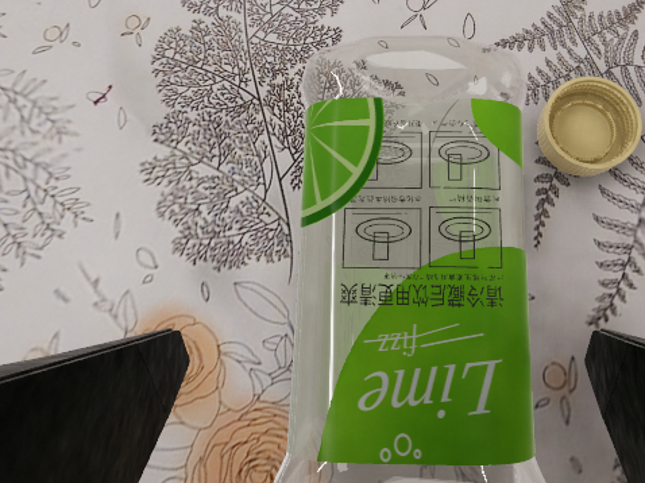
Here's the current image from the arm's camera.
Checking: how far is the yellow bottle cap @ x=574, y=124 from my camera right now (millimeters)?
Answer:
166 millimeters.
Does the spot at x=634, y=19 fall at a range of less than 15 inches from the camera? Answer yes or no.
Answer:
Yes.
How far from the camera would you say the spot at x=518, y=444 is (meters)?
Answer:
0.111 meters.
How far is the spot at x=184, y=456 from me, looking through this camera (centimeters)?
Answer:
18.0 centimeters.
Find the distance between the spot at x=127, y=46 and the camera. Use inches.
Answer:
7.8 inches.
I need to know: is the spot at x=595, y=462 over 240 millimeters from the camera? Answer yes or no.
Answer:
No.
